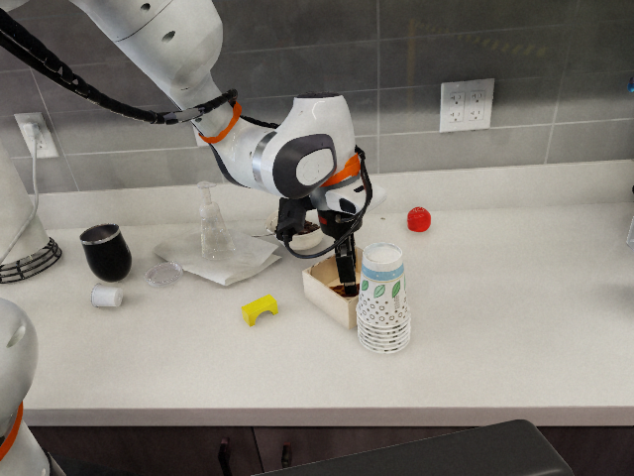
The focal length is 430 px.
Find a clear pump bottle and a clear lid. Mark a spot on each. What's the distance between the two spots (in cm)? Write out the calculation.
Clear pump bottle: pixel (213, 240), depth ≈ 96.7 cm
Clear lid: pixel (170, 268), depth ≈ 98.3 cm
Offset in the image plane ≈ 11.9 cm
Depth offset = 98.3 - 96.7 = 1.6 cm
Distance = √(offset in the image plane² + depth offset²) = √(11.9² + 1.6²) = 12.0 cm
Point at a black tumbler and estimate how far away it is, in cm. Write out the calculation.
Position in the image: (102, 254)
Edges: (94, 226), (119, 280)
Apparent size = √((119 - 94)² + (280 - 226)²) = 60 px
Physical size ≈ 13.2 cm
Depth = focal length × physical size / apparent size = 430 × 13.2 / 60 = 94.6 cm
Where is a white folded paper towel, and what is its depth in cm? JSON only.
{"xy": [255, 259], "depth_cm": 97.5}
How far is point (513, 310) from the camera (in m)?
0.773
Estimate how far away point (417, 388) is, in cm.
64.8
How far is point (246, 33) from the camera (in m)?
0.933
